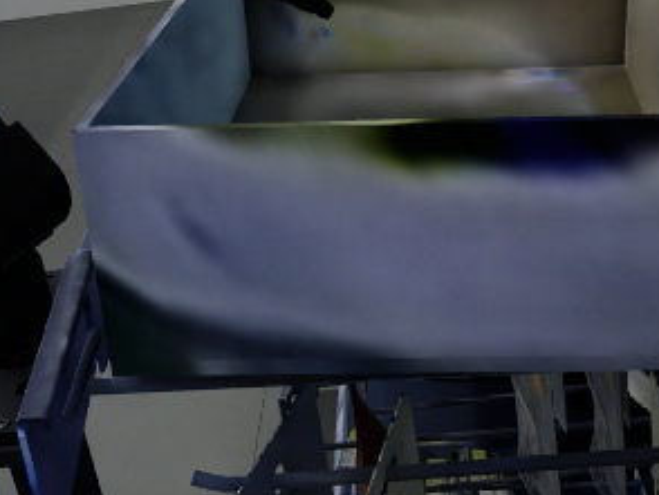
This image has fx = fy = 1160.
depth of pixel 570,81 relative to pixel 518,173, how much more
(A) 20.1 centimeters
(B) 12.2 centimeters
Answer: (A)
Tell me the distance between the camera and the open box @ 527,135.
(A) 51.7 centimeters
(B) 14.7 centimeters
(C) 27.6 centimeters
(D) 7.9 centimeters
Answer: (C)
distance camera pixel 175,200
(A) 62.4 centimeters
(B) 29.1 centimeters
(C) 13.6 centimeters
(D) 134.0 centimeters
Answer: (B)
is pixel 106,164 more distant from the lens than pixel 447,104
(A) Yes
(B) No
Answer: (B)
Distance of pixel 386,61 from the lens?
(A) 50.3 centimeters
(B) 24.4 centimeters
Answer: (A)
